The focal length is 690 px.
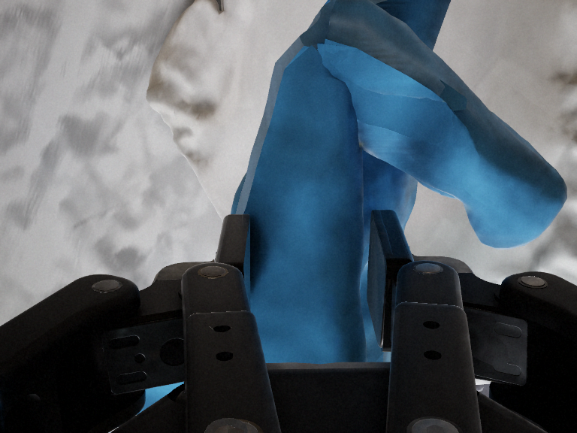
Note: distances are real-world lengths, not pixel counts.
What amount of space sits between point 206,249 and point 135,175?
0.295ft

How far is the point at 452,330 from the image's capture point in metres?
0.11

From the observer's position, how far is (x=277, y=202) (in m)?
0.18

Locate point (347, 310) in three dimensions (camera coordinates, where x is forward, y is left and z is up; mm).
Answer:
(182, -15, -25)

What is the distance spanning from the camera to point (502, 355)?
133 millimetres

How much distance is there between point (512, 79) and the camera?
397 millimetres

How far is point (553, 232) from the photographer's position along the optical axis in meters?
0.40

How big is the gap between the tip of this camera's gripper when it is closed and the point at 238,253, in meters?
0.04

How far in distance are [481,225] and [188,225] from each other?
413mm

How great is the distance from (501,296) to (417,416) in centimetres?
5.2

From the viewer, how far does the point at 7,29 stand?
0.62 m

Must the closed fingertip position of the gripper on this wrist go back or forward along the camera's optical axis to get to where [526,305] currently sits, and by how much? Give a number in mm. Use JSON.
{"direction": "back", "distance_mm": 59}

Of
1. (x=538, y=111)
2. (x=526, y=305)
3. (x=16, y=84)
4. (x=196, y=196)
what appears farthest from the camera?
(x=16, y=84)

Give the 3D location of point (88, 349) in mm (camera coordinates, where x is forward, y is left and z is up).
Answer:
(130, 38, -25)

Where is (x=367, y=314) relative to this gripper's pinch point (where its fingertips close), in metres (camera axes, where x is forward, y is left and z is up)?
(0.133, -0.031, -0.037)

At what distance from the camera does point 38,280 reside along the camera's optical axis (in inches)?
26.55

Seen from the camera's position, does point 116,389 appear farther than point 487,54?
No

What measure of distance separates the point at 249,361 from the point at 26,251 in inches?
24.58

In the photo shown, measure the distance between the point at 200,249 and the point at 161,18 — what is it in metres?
0.19

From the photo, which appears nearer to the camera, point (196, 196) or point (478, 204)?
point (478, 204)

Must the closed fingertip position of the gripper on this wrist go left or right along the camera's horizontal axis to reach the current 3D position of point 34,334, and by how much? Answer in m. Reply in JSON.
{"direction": "left", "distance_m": 0.048}

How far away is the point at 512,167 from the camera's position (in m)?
0.19

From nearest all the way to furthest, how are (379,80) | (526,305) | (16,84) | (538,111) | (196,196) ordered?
(526,305), (379,80), (538,111), (196,196), (16,84)

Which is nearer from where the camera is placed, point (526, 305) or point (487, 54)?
point (526, 305)

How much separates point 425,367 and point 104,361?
2.51 inches

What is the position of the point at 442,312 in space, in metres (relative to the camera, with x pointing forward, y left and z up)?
(0.112, -0.025, -0.015)

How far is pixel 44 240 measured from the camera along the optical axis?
2.163 ft
